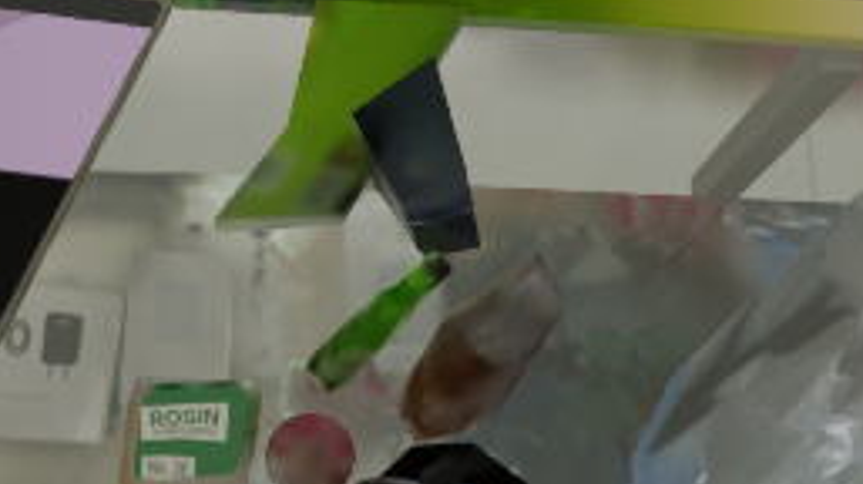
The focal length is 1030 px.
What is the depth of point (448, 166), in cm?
49.2
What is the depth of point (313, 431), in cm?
53.1
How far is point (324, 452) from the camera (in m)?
0.529
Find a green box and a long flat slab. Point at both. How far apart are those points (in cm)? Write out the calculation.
Green box: pixel (280, 196), depth: about 56.5 cm
Long flat slab: pixel (55, 42), depth: about 58.8 cm
Offset across the image: about 16.1 cm
Depth offset = 58.8 - 56.5 = 2.3 cm
Distance = sqrt(offset across the image^2 + depth offset^2) = sqrt(16.1^2 + 2.3^2) = 16.3 cm
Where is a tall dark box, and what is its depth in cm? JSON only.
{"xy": [391, 146], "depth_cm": 49.2}
